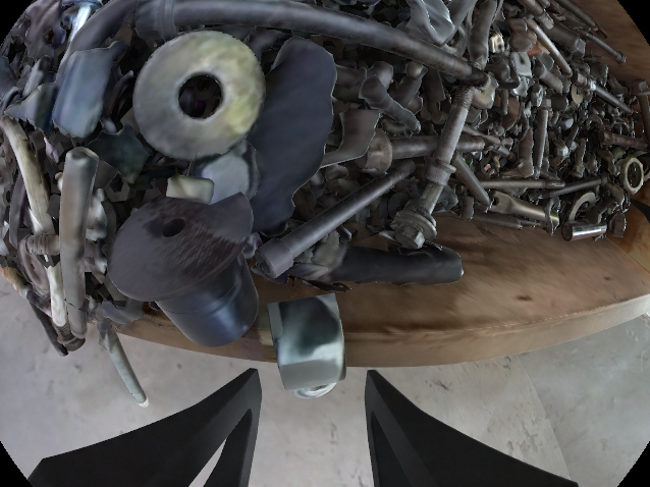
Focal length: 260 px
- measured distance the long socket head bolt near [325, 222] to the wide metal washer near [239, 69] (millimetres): 58
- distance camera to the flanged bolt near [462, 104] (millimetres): 95
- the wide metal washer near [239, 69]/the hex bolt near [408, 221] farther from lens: hex bolt
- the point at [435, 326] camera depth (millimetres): 99
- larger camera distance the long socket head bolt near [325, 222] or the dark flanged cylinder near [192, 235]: long socket head bolt
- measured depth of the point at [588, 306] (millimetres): 98
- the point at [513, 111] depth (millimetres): 118
